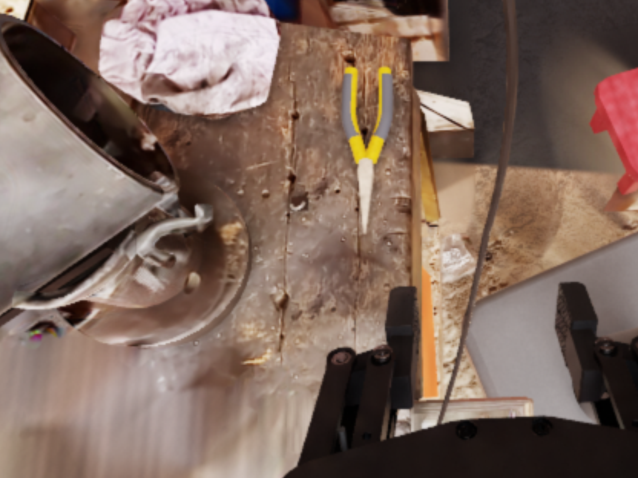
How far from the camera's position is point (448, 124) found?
113.1 centimetres

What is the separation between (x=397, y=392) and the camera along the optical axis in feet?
0.445

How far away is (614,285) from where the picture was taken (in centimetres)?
86.6

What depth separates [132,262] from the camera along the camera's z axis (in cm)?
39.8

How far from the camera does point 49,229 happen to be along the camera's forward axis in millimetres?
307

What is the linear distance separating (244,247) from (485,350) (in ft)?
1.909

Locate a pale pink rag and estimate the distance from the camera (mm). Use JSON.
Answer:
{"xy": [157, 36], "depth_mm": 571}

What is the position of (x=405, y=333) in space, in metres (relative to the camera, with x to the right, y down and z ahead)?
(0.027, 0.026, 0.145)

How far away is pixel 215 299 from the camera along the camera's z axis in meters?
0.478

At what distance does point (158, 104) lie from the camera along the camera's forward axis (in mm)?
558

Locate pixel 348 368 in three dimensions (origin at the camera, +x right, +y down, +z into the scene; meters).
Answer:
(0.011, 0.032, 0.135)

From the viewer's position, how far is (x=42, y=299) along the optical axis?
0.329 m
